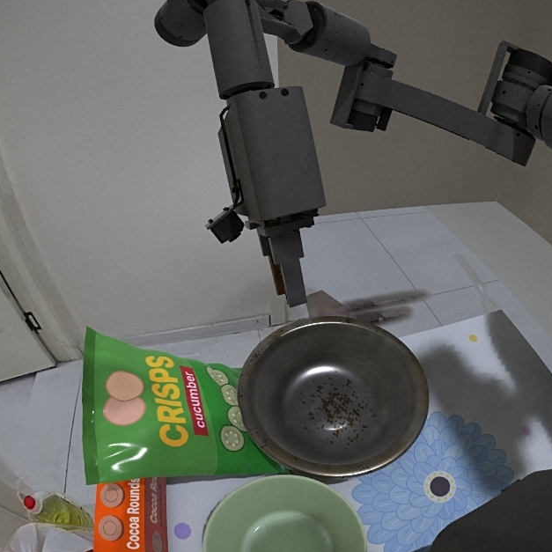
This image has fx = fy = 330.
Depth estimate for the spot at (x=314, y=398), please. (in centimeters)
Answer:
~34.6 centimeters.
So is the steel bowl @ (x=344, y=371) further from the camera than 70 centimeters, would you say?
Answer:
No.
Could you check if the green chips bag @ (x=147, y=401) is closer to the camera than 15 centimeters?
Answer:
No.
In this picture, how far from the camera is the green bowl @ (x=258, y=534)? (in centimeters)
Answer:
~22.9 centimeters.
